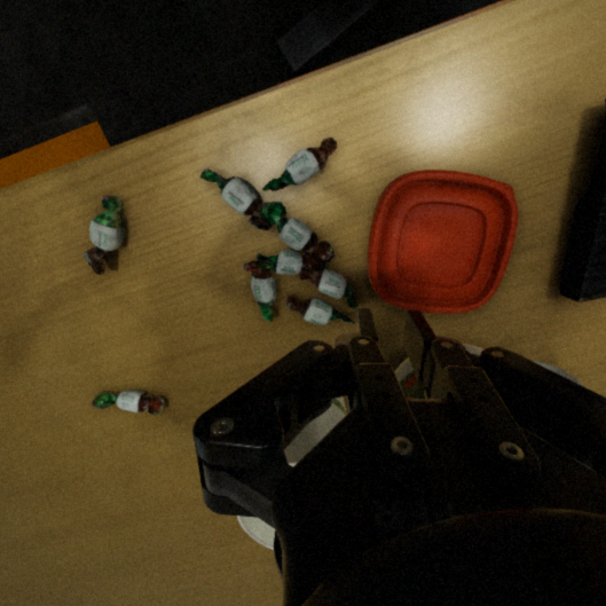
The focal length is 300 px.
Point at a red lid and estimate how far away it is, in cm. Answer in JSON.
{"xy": [445, 215], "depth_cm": 23.8}
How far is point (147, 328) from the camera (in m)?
0.279
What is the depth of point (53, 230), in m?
0.250
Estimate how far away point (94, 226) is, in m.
0.234
